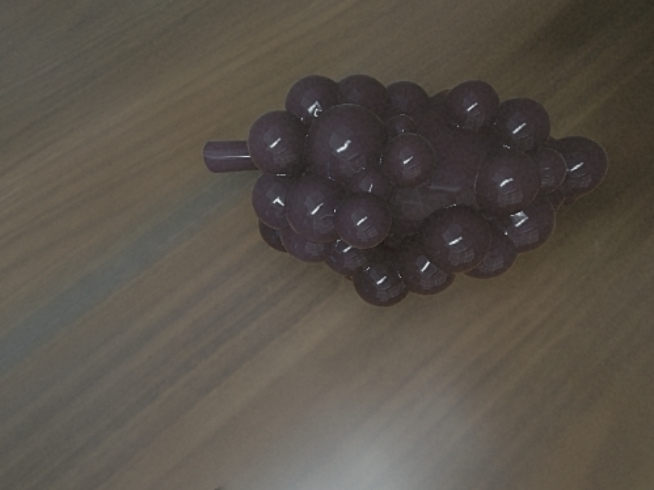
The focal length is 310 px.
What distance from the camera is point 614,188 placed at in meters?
0.13

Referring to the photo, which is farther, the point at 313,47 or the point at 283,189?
the point at 313,47

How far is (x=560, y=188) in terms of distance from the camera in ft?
0.31

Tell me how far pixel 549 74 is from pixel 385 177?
0.14 m

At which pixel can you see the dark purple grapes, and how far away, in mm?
[454,177], 89 mm

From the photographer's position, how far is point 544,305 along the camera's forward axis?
117mm

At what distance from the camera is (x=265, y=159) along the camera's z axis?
0.09m

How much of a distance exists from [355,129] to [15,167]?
7.98 inches

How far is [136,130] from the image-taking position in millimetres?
178

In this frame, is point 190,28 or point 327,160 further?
point 190,28

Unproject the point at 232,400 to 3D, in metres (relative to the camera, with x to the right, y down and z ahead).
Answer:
(-0.036, 0.061, 0.127)

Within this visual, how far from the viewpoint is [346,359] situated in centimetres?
12.4

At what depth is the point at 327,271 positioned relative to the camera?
13.6 cm

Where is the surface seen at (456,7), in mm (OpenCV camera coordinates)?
(78, -141, 172)

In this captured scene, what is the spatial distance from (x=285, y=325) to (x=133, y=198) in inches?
4.07

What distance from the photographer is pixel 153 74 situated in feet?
0.62

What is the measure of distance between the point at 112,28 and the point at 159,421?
235mm

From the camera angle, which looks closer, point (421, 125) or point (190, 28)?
point (421, 125)
